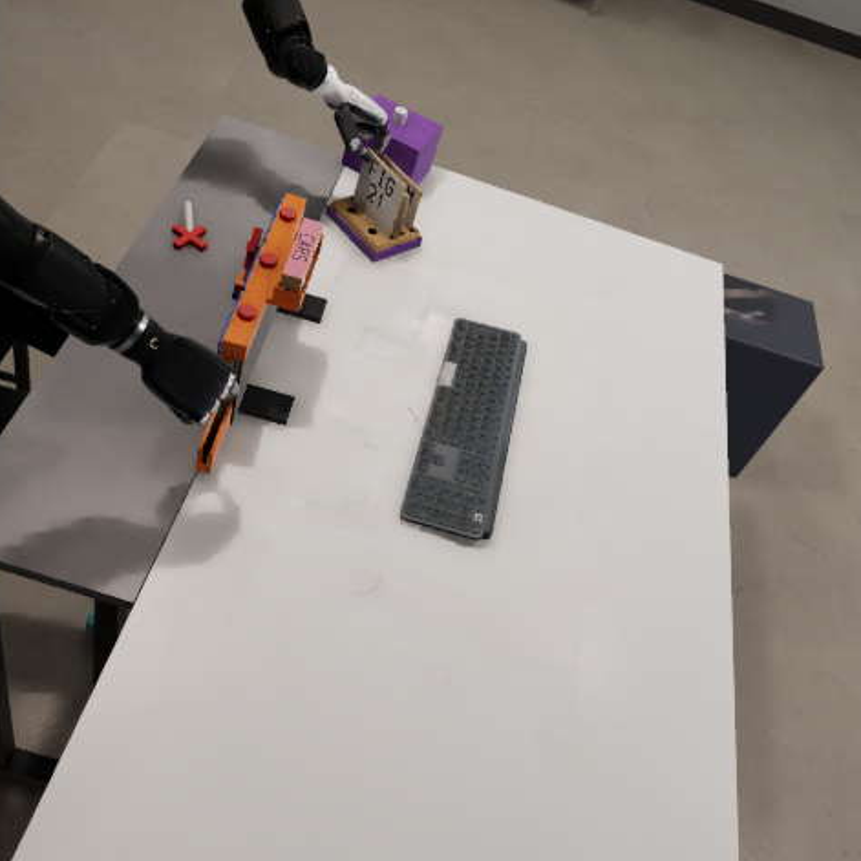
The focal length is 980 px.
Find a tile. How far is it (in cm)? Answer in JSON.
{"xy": [381, 201], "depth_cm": 165.3}
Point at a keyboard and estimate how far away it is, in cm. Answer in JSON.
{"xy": [481, 357], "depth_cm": 156.6}
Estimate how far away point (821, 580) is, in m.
2.470
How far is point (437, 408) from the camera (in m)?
1.473
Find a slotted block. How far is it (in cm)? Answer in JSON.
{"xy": [364, 225], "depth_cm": 167.7}
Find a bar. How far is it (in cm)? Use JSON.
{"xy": [309, 227], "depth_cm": 135.3}
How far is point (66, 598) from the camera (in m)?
1.920
